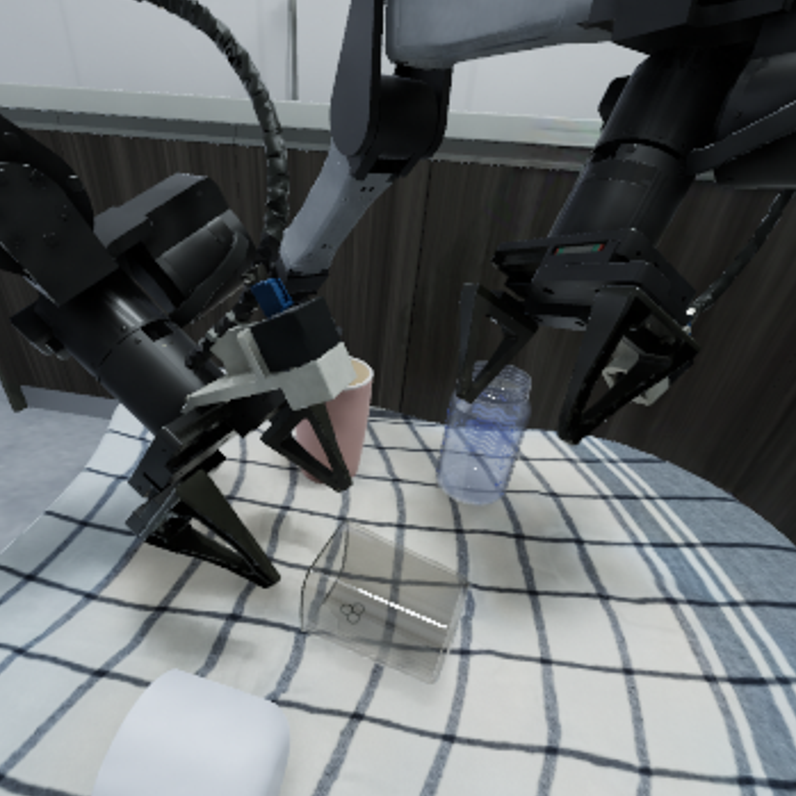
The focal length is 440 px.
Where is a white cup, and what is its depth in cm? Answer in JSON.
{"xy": [176, 751], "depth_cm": 18.1}
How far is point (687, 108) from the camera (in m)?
0.223
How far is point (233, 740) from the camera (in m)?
0.186
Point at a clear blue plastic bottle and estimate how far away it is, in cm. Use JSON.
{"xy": [477, 436], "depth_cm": 37.6}
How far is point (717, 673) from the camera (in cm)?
29.5
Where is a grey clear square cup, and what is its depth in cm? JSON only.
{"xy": [368, 591], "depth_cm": 26.0}
